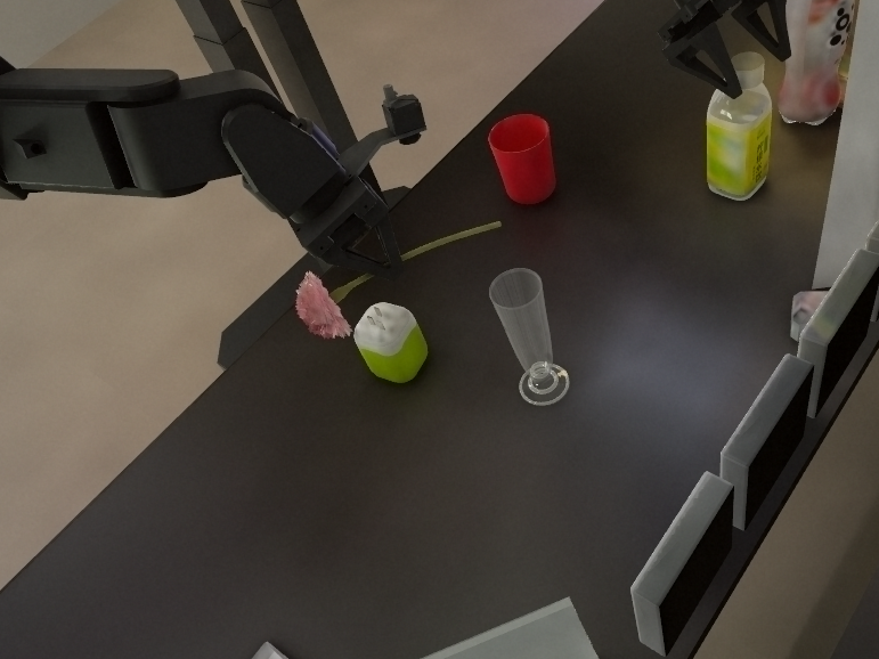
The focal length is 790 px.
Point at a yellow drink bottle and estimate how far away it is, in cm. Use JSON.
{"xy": [749, 115], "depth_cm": 80.9}
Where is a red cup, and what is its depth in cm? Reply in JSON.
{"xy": [529, 144], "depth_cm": 97.9}
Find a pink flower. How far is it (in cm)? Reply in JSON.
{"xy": [314, 315], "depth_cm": 64.4}
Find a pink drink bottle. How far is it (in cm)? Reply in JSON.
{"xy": [806, 89], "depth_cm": 90.7}
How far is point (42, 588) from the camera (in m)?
0.811
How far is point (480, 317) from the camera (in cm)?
88.9
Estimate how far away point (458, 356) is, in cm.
86.3
